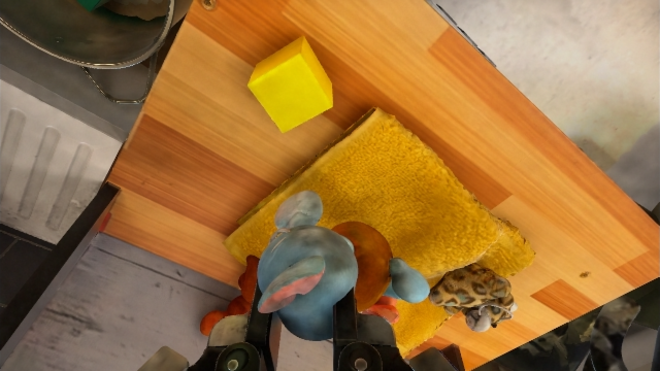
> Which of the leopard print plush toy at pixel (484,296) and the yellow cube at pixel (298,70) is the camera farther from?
leopard print plush toy
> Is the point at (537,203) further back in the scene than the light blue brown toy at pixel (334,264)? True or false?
True.
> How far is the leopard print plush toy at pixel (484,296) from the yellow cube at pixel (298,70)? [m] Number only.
0.183
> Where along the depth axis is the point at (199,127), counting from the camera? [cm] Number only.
20.8
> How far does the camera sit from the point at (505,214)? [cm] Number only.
25.3
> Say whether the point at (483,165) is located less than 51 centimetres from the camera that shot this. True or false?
True.
